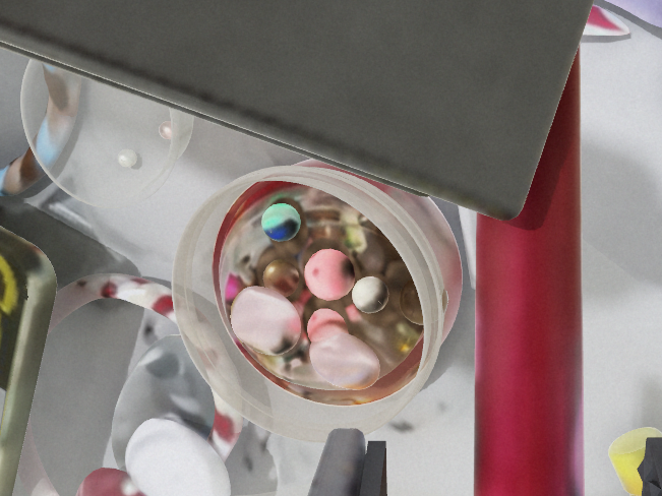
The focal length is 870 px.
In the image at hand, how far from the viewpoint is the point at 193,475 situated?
0.36 metres

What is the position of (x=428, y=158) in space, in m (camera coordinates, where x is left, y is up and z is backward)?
(-0.008, 0.008, -0.074)

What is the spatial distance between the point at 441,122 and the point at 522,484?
0.04 meters

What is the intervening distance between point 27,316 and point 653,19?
0.826 ft

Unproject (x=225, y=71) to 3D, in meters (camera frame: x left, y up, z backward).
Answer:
(0.008, 0.013, -0.067)

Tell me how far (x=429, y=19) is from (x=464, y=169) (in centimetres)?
1.3

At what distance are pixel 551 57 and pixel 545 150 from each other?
12mm

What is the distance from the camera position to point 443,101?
7.3 centimetres

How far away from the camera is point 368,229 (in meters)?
0.32

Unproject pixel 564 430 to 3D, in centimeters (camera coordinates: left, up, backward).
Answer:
(-2.5, -1.9, -9.1)

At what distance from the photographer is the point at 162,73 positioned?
0.07m

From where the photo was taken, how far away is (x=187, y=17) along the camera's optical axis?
0.07 meters

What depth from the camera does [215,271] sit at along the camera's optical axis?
0.36 meters

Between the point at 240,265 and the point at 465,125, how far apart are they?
0.28 metres

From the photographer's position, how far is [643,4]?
0.27 m

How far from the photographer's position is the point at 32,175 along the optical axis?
15.88 inches

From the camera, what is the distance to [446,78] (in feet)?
0.24
